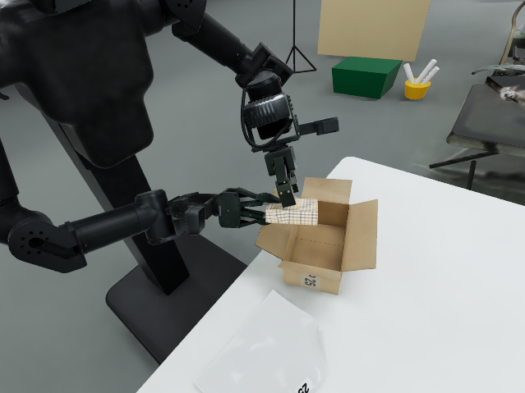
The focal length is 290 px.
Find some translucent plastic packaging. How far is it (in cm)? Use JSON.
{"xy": [288, 371], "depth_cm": 60.1}
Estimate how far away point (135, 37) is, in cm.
60.6
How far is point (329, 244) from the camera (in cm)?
81.8
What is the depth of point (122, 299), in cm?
142.5
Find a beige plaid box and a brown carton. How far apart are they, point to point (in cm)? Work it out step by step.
Beige plaid box: pixel (296, 216), depth ≈ 58.3 cm
Brown carton: pixel (313, 253), depth ≈ 80.4 cm
Offset in the image plane ≈ 14.7 cm
Depth offset = 80.4 - 58.3 = 22.1 cm
Total distance = √(offset in the image plane² + depth offset²) = √(14.7² + 22.1²) = 26.5 cm
